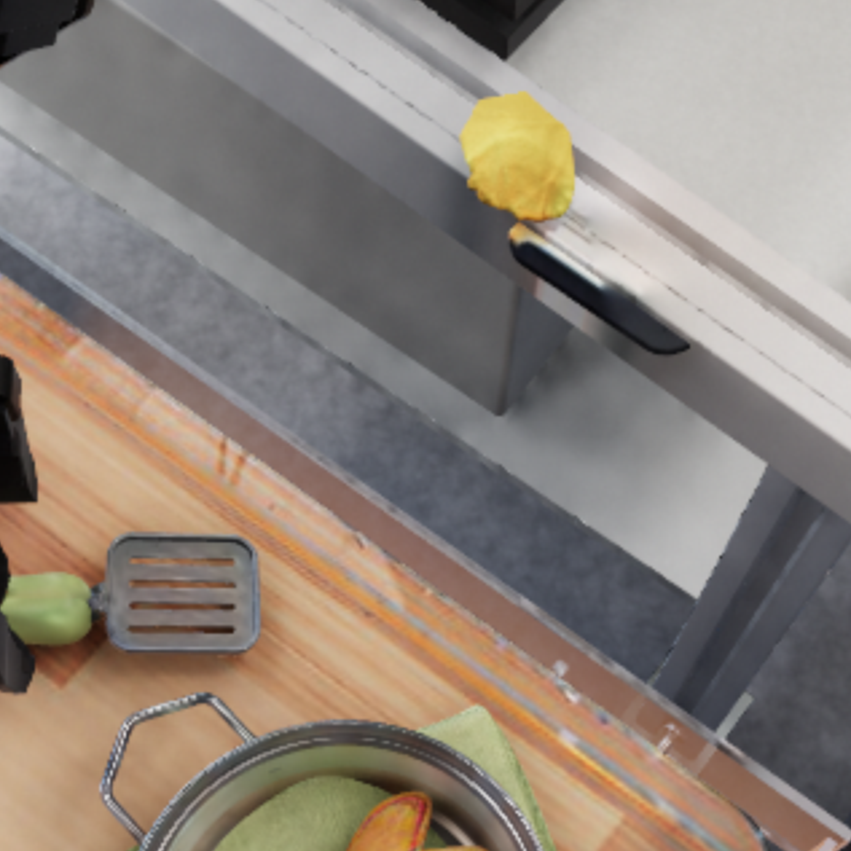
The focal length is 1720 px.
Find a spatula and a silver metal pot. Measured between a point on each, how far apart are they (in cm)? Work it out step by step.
Spatula: at (33, 618), depth ≈ 43.5 cm
Silver metal pot: at (479, 820), depth ≈ 42.3 cm
Offset in the image plane ≈ 12.3 cm
Depth offset = 43.5 - 42.3 = 1.2 cm
Straight-line distance = √(offset in the image plane² + depth offset²) = √(12.3² + 1.2²) = 12.4 cm
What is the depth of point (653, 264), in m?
0.50
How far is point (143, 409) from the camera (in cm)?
47.2
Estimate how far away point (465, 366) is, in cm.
85.4
